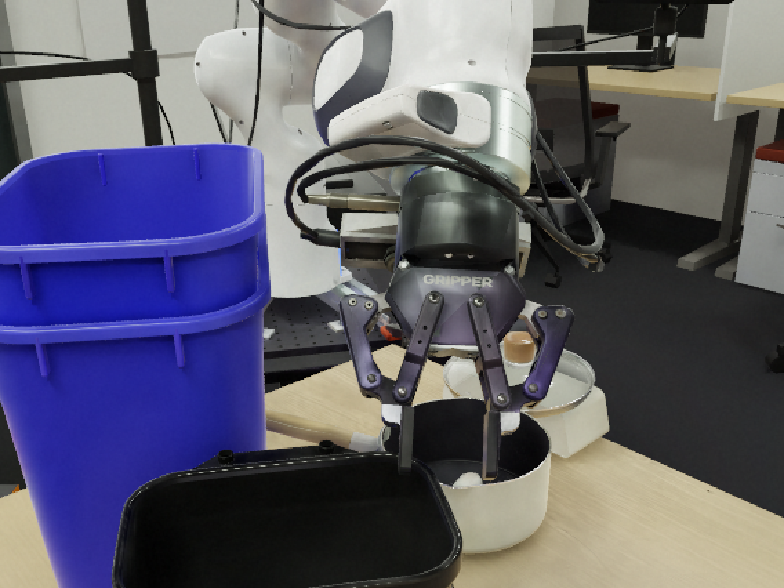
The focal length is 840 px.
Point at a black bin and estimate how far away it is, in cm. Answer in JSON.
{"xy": [349, 544], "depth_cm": 56.6}
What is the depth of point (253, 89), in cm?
116.3
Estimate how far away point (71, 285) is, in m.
0.505
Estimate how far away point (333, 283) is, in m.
1.315
